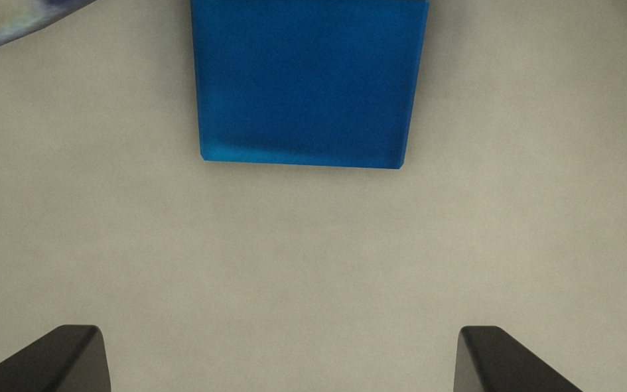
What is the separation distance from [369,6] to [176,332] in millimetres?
82

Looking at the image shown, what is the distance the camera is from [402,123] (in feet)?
0.41

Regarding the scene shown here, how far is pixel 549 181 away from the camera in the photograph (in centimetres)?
14.8

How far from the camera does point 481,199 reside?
15.0cm

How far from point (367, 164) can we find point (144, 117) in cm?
3.6

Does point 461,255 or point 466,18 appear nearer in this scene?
point 466,18

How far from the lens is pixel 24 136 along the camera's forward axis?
0.470ft

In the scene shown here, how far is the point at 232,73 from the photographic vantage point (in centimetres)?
11.8

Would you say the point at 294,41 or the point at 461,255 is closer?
the point at 294,41

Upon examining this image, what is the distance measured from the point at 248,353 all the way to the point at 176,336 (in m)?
0.01

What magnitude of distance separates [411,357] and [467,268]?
0.02 meters

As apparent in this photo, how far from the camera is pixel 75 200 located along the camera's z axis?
5.94 inches

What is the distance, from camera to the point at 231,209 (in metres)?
0.15

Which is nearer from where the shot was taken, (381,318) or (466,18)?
(466,18)

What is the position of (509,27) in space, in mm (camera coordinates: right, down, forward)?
(28, -24, 131)

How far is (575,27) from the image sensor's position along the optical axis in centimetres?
13.1

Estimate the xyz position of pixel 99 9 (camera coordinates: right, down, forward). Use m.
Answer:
(-0.030, -0.026, 0.130)
